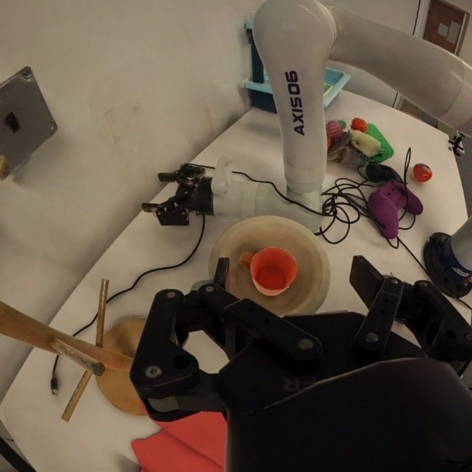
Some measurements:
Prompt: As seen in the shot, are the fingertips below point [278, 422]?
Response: no

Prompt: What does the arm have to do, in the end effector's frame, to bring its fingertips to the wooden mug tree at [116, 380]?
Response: left 229 mm / down 241 mm / forward 46 mm

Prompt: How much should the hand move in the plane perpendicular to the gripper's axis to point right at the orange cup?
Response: left 1 mm / down 68 mm

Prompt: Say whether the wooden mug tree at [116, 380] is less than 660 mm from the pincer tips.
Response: yes

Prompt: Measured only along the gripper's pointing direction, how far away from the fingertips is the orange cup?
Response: 142 mm

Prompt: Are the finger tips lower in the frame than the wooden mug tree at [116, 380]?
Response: no

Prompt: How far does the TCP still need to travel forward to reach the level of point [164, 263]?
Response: 231 mm

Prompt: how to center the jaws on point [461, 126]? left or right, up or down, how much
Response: right 229 mm / up 139 mm

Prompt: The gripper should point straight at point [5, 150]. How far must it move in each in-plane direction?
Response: left 307 mm / up 109 mm

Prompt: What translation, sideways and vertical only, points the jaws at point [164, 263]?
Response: left 180 mm / down 119 mm

